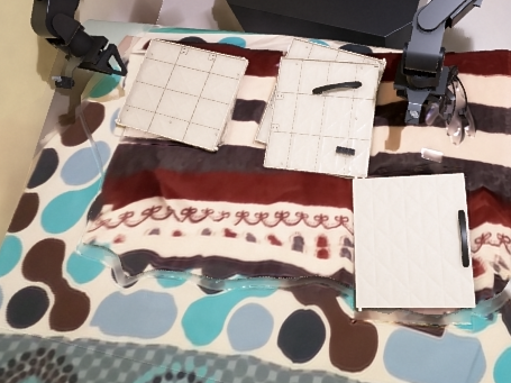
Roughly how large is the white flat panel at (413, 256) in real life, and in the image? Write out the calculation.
Real size ≈ 27.7 cm
Opposite edges: (411, 176), (415, 307)
Size in the image = √((415 − 411)² + (307 − 176)²) = 131 px
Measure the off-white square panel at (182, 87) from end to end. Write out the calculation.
Real size ≈ 24.7 cm
Opposite edges: (168, 137), (194, 47)
Size in the image = √((194 − 168)² + (137 − 47)²) = 94 px
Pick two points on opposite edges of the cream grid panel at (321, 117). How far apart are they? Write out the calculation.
Real size ≈ 28.2 cm
Opposite edges: (315, 172), (328, 59)
Size in the image = √((328 − 315)² + (172 − 59)²) = 114 px
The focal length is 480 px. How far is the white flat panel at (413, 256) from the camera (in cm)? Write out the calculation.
Distance = focal length × real size / size in the image = 480 × 27.7 / 131 = 101.5 cm
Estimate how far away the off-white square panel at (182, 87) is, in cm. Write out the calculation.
Distance = focal length × real size / size in the image = 480 × 24.7 / 94 = 126.1 cm
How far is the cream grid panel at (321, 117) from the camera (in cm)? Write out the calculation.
Distance = focal length × real size / size in the image = 480 × 28.2 / 114 = 118.7 cm
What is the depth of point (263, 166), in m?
1.139
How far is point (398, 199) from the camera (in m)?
1.058
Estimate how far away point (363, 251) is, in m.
1.045
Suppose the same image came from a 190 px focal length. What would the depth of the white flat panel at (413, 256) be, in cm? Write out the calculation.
Distance = focal length × real size / size in the image = 190 × 27.7 / 131 = 40.2 cm
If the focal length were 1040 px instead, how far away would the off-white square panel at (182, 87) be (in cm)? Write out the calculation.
Distance = focal length × real size / size in the image = 1040 × 24.7 / 94 = 273.3 cm
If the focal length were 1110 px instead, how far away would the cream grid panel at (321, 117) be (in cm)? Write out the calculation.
Distance = focal length × real size / size in the image = 1110 × 28.2 / 114 = 274.6 cm
